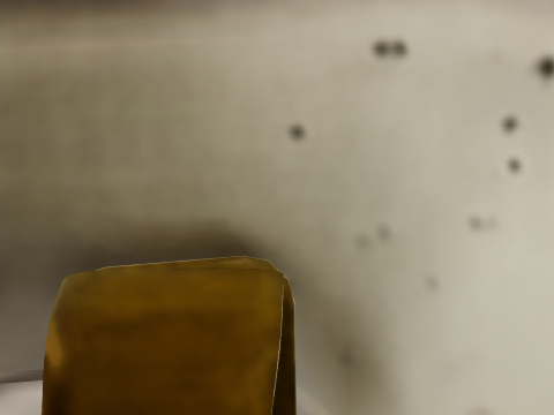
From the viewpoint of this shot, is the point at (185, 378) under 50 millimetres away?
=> No.
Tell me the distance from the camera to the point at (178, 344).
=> 88 millimetres.
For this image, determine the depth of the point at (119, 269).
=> 101 millimetres.
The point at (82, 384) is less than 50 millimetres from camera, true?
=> No.
